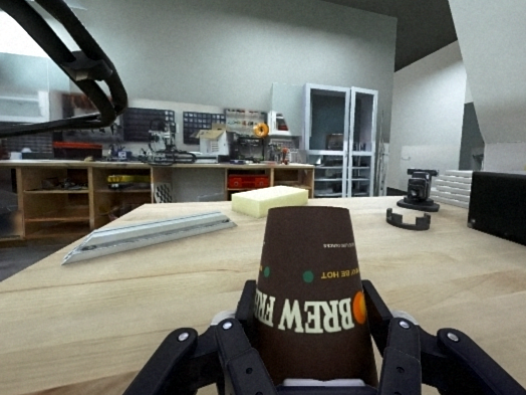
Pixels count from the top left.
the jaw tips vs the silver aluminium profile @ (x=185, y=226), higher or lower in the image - lower
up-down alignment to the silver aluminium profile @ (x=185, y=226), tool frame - 4.5 centimeters down
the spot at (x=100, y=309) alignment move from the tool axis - 23.1 centimeters to the left, 7.8 centimeters down
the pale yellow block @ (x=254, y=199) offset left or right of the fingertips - 11.4 centimeters to the left
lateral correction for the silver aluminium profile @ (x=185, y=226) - left
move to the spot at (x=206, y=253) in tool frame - 16.4 centimeters to the left, 7.4 centimeters down, 21.7 centimeters forward
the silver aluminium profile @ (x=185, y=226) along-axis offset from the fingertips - 28.1 centimeters
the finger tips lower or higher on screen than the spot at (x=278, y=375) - higher
